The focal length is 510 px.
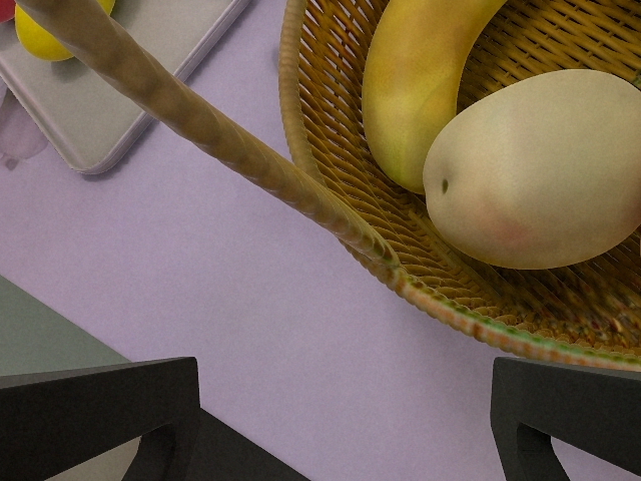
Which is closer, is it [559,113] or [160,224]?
[559,113]

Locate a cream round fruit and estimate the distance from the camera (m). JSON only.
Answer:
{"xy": [575, 171], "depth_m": 0.147}

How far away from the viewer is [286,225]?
0.913 ft

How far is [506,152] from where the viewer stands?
6.07 inches

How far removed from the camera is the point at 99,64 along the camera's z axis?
2.94 inches

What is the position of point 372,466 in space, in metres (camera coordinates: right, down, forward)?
(0.022, 0.097, 0.219)

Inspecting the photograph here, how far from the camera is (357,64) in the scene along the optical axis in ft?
0.786

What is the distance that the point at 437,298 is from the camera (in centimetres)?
14.0

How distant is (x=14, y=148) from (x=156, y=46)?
15.0cm

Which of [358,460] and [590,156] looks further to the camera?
[358,460]

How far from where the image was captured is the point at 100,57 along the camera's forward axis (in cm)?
7.3

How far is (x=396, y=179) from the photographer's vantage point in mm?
222

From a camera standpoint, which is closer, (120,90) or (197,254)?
(120,90)

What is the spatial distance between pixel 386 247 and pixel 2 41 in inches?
19.24

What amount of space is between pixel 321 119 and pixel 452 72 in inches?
2.44

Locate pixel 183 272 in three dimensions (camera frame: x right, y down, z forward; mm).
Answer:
(-79, 18, 300)

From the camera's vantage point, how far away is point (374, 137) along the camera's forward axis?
8.78 inches
